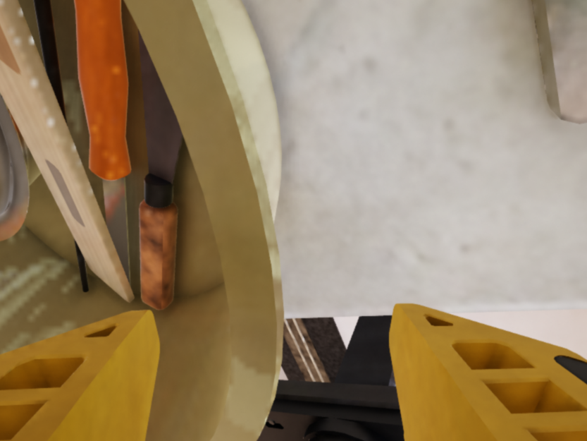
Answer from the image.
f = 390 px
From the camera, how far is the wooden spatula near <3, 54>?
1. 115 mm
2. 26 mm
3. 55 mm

1

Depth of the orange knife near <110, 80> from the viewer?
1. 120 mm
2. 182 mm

2

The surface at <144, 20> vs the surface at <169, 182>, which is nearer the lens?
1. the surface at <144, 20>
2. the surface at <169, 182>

1

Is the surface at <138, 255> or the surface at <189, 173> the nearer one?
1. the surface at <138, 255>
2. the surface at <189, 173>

2

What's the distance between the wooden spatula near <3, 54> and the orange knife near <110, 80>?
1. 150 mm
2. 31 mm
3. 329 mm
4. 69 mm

4

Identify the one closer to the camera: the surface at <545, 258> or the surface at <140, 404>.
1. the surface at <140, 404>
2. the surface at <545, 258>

1

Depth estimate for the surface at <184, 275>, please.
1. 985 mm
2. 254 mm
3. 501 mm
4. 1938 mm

2

